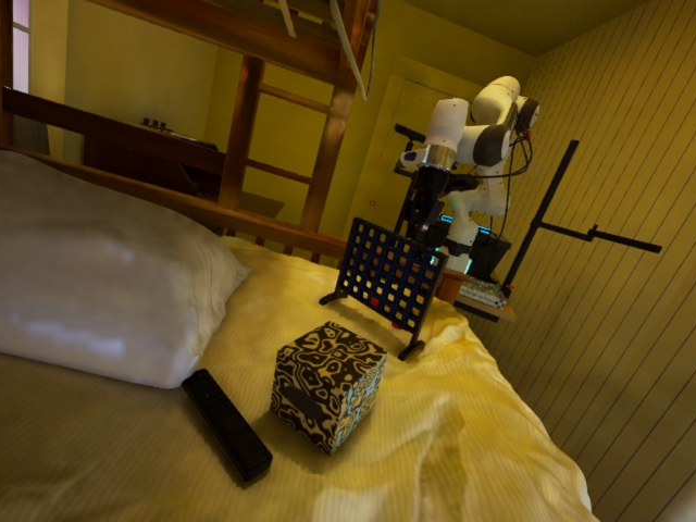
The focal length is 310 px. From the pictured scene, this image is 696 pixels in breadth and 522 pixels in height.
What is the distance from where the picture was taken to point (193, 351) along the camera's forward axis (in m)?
0.41

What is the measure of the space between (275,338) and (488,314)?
0.96 metres

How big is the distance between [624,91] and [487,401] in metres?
2.23

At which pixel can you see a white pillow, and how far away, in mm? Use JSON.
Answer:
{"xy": [64, 286], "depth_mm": 406}

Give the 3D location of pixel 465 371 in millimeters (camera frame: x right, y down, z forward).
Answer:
(231, 218, 608)

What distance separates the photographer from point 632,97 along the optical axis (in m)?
1.76

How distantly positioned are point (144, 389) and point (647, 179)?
7.210 feet

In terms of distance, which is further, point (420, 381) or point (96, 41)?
point (96, 41)

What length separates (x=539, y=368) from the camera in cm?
188.4

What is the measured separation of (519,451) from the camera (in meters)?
0.47

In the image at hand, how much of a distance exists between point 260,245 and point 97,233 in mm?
633

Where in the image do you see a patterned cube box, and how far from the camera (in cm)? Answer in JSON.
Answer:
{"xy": [314, 380], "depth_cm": 39.5}

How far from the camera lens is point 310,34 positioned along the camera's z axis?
0.80 m

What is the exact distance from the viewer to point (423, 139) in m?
1.27

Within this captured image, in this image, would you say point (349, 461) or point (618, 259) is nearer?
point (349, 461)

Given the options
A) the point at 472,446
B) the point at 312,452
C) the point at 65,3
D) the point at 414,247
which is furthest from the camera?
the point at 65,3

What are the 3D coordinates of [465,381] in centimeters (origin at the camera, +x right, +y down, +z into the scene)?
(22.2, 22.7, 58.3)

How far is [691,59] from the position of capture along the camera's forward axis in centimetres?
151.5

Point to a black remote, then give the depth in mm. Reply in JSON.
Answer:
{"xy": [231, 438], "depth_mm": 360}

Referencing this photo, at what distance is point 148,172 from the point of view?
142.9cm
